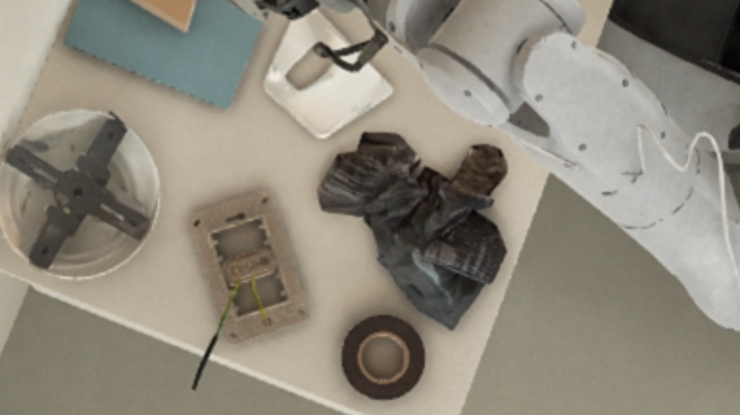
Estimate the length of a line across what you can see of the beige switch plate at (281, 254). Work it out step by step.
Physical size ≈ 11.8 cm
Edges: (203, 209), (247, 339)
Size in the image = sqrt((247 - 203)^2 + (339 - 209)^2) = 137 px
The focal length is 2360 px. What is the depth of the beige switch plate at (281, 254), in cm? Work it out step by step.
Depth = focal length * physical size / size in the image = 2360 * 11.8 / 137 = 203.3 cm
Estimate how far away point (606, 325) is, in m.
2.815
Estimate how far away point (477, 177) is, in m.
2.065
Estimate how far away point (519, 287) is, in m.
2.818
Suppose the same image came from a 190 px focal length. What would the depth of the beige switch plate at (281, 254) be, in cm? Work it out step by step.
Depth = focal length * physical size / size in the image = 190 * 11.8 / 137 = 16.4 cm
